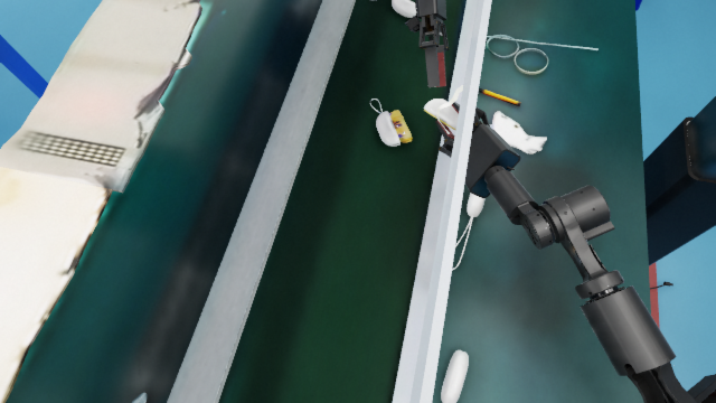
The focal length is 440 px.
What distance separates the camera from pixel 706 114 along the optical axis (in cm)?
87.3

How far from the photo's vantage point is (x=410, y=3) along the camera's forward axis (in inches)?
46.90

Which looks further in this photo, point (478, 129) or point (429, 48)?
point (429, 48)

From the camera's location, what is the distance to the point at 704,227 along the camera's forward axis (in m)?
1.02

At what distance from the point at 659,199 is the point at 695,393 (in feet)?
1.76

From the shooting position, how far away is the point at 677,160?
931mm

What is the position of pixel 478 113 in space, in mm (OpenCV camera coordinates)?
(229, -168, 841)

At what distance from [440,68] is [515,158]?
305mm

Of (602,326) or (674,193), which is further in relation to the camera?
(674,193)

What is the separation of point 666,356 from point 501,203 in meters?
0.28

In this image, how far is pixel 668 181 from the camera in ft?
3.12

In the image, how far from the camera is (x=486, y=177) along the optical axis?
2.432 ft

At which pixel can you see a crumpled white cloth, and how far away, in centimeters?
(503, 125), 100.3 centimeters

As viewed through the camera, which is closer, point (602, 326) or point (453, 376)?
point (602, 326)

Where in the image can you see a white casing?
(451,393)

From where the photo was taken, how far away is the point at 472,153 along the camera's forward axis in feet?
2.57

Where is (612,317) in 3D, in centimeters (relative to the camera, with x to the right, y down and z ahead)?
(32.2, 14.6, 55.8)

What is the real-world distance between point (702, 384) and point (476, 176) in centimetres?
42.2

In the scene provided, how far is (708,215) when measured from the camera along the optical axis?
38.22 inches
